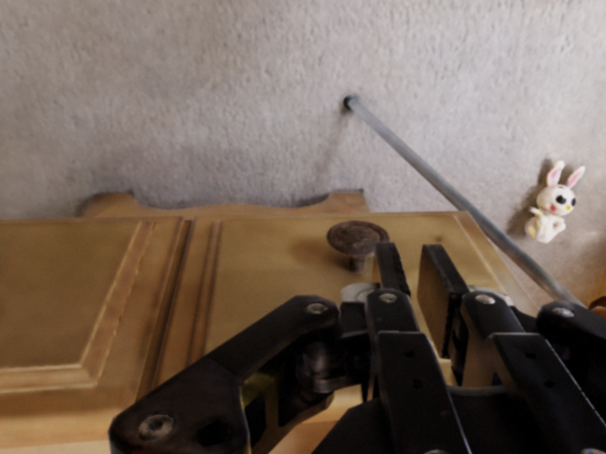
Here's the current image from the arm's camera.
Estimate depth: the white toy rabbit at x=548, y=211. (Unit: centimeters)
Maybe 77 centimeters.
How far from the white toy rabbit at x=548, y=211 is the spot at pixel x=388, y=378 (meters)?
About 0.78 meters, straight-line.
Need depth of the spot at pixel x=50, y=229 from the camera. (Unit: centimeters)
I'd estimate 29 centimeters.
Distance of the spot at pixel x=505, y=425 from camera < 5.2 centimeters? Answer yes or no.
no
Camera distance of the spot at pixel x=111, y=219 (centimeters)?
Roughly 31 centimeters.
